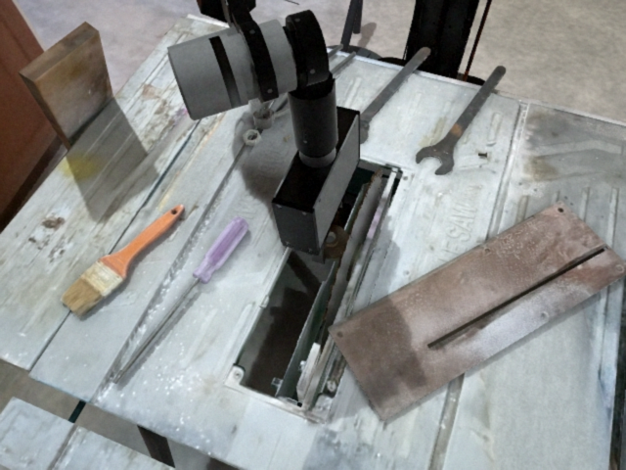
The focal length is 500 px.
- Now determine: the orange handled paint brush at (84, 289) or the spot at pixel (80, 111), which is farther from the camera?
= spot at pixel (80, 111)
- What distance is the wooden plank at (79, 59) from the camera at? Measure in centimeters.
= 60.5
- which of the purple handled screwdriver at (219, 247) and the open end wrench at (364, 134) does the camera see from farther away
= open end wrench
